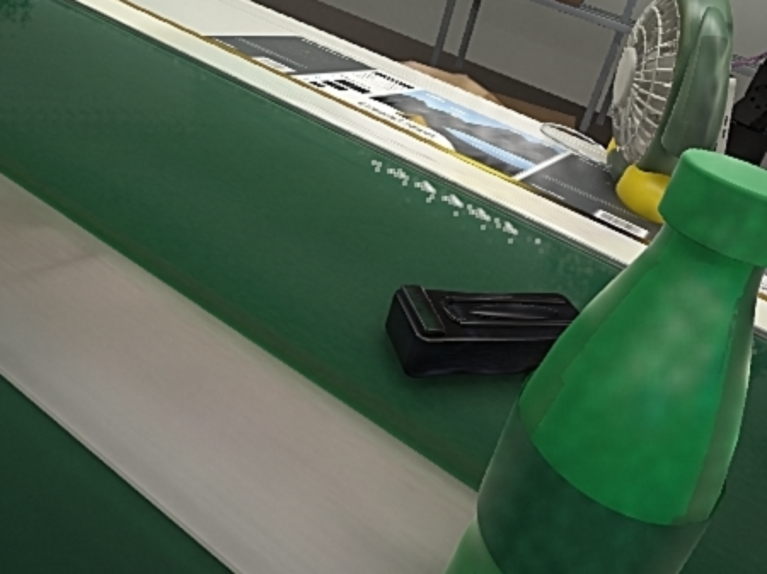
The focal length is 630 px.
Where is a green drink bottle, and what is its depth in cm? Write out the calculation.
Pixel: (590, 535)
Edges: (503, 431), (712, 518)
Size in pixels = √((712 − 503)² + (518 − 431)²) = 226 px
Actual size ≈ 5.4 cm
Distance from the camera = focal length × actual size ÷ size in pixels = 630 × 5.4 ÷ 226 = 15.1 cm
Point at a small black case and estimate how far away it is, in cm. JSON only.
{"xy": [445, 332], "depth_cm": 31.1}
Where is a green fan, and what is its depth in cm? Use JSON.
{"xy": [684, 36], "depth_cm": 59.0}
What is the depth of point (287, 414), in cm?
26.7
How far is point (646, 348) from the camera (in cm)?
14.0
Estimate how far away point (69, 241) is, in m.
0.33
